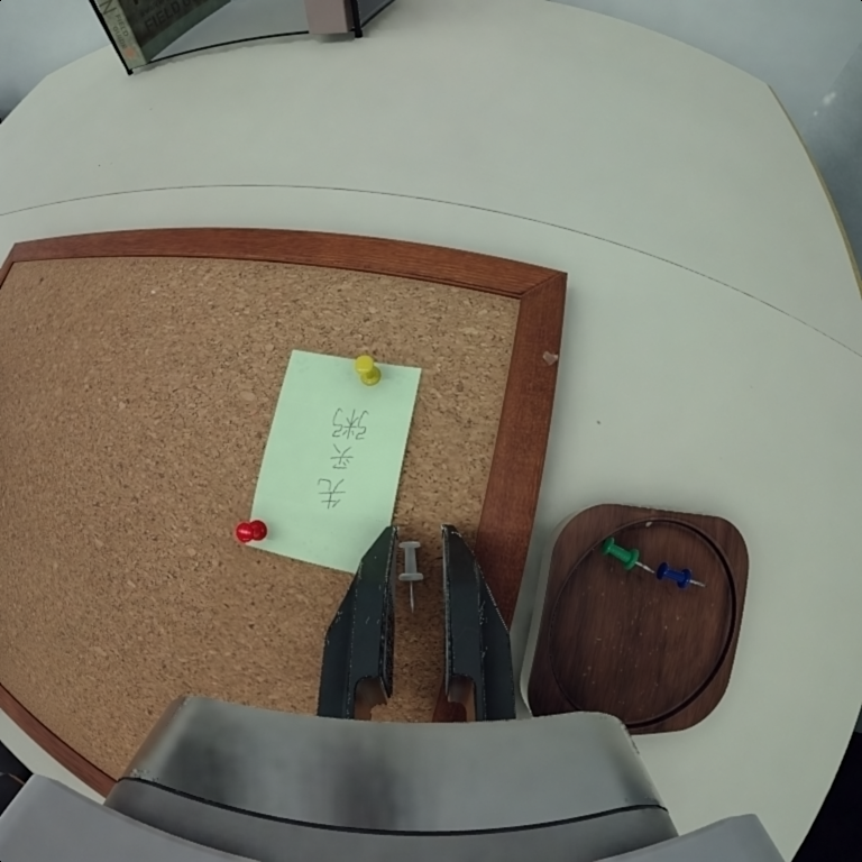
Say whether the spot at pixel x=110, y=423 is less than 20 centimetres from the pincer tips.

yes

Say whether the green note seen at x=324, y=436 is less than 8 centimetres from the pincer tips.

yes

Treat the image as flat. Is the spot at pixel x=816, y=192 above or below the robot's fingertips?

above

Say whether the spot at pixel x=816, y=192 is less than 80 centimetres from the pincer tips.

yes

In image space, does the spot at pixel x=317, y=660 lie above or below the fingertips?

below

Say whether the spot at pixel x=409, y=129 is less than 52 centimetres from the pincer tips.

yes

